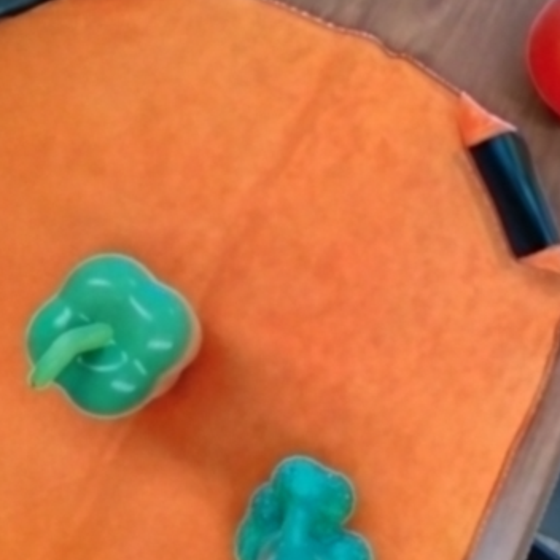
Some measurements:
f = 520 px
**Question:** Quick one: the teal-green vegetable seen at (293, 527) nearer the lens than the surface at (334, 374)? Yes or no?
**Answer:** Yes

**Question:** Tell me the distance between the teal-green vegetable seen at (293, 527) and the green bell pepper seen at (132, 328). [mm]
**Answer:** 79

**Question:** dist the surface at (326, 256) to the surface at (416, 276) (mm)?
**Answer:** 36

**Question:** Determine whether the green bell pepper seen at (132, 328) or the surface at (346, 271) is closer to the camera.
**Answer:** green bell pepper seen at (132, 328)

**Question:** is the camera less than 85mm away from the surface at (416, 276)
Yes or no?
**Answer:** No

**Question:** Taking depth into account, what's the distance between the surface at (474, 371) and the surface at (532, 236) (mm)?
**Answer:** 56

